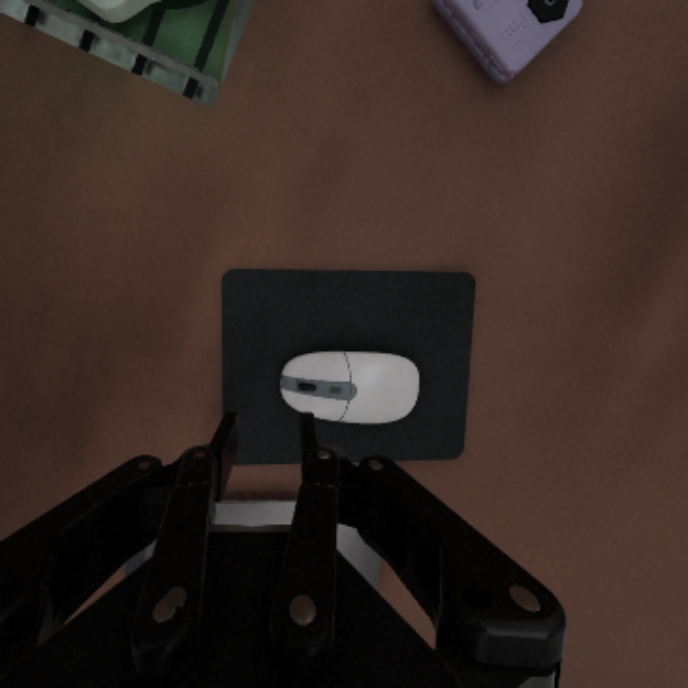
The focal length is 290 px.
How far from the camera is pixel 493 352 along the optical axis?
0.286 metres

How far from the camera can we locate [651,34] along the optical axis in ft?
0.839

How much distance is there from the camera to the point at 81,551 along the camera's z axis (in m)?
0.079

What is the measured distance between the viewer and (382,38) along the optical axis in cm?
19.7

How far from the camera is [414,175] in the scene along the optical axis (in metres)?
0.230

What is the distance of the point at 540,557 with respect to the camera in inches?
13.81

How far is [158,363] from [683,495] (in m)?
0.502

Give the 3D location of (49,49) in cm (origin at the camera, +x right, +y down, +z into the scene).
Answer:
(-21.1, -21.2, 13.4)

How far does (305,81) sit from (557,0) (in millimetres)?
189

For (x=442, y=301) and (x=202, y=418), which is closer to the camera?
(x=202, y=418)

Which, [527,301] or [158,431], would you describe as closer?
[158,431]

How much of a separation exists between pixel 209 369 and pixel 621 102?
40.3cm

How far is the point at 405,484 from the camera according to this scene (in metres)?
0.108

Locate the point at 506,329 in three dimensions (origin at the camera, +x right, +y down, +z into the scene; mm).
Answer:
(128, -21, 285)

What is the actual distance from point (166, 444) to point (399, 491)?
0.690 feet

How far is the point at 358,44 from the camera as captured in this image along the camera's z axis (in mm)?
193

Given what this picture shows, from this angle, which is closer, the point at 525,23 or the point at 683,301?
the point at 525,23
